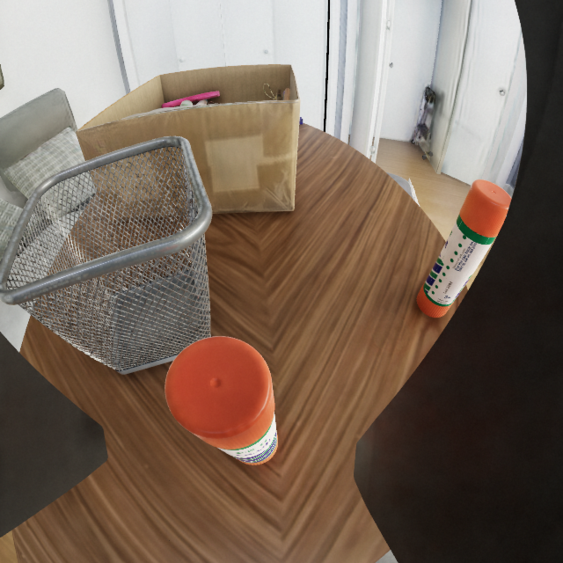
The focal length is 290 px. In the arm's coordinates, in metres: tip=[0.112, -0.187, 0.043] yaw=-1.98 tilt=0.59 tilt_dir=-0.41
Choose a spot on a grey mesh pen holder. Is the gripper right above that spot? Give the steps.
Grey mesh pen holder: at (145, 320)
Going straight down, the gripper lands at: (251, 471)
Gap right in the image ~ -0.082 m
Gap up in the image ~ 0.095 m
Image right, in the arm's axes = (cos(yaw), sin(yaw)) = (cos(-1.98), sin(-1.98)) = (-0.398, -0.917)
Image up, in the arm's axes = (-sin(yaw), cos(yaw)) = (0.917, -0.398)
Move = gap right * image right + gap up * image up = -0.082 * (-0.398, -0.917) + 0.095 * (0.917, -0.398) = (0.120, 0.037) m
New position = tip + move = (0.112, -0.187) + (0.120, 0.037) = (0.232, -0.150) m
Length of the move = sqrt(0.120**2 + 0.037**2) = 0.126 m
Lined up (within 0.02 m)? 0.126 >= 0.02, so no
